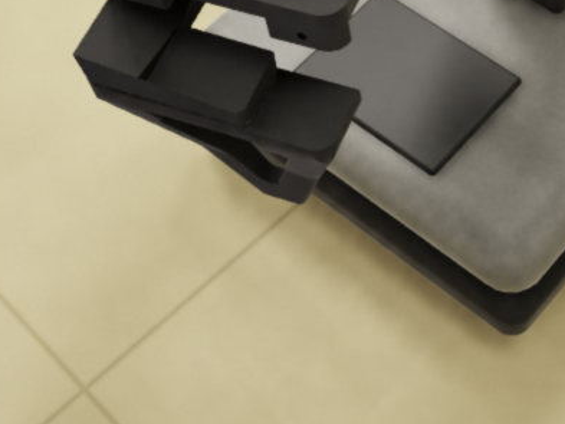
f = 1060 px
In this image, the depth of point column 72, row 411 is roughly 1.21 metres.
Measured in 3D, the distance from point column 521, row 12 to point column 134, row 303 is 0.55 metres.
Point column 125, row 296 appears at a camera distance of 1.27 metres.
The camera depth at point column 348, row 63 is 1.13 metres.
